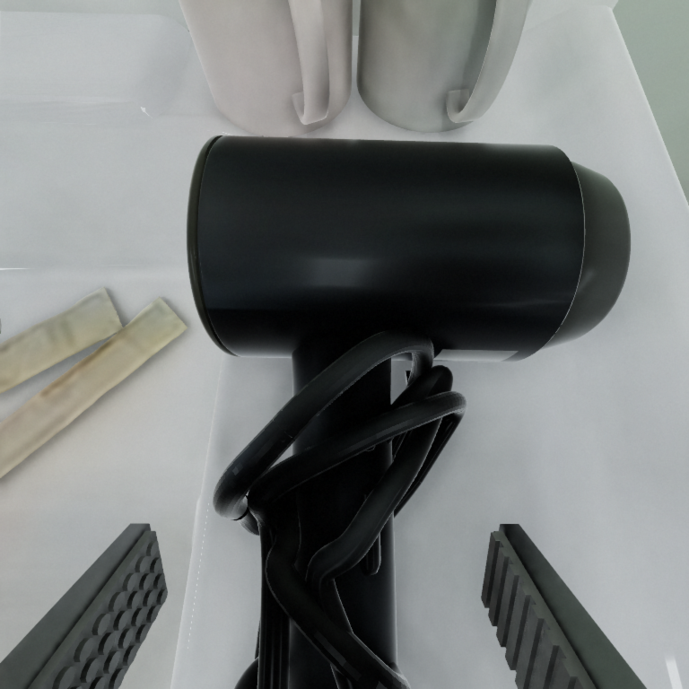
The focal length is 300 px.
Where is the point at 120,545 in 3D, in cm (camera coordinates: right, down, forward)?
(-5.2, 4.6, 7.0)

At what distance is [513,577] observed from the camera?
0.213ft

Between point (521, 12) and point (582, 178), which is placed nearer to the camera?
point (582, 178)

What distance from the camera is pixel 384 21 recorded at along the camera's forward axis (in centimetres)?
14.2

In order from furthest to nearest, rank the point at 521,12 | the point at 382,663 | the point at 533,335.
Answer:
1. the point at 521,12
2. the point at 533,335
3. the point at 382,663

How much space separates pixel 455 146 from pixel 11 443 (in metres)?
0.356

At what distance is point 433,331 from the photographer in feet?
0.280

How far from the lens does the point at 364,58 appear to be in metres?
0.166

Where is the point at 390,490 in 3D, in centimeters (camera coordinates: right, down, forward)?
(1.1, 3.5, 7.3)

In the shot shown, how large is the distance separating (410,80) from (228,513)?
0.664 ft

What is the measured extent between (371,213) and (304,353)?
0.042 meters

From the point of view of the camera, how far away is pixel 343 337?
87mm

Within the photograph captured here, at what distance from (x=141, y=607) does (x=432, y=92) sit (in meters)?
0.230

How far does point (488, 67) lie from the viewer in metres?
0.124

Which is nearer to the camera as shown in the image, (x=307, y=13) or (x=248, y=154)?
(x=248, y=154)

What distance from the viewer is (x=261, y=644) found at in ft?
0.219

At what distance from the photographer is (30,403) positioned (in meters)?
0.250
